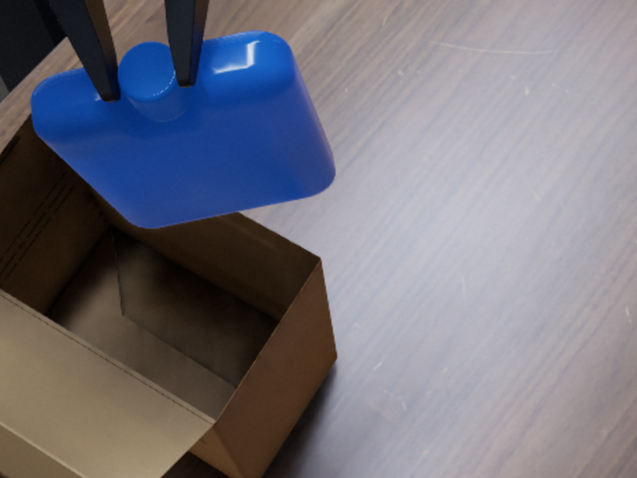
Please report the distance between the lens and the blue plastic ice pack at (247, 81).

That's 41.5 cm.

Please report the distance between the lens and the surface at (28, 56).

That's 115.1 cm.

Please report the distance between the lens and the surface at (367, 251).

That's 72.3 cm.

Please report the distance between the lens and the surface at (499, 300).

That's 70.8 cm.

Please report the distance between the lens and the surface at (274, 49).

That's 41.8 cm.

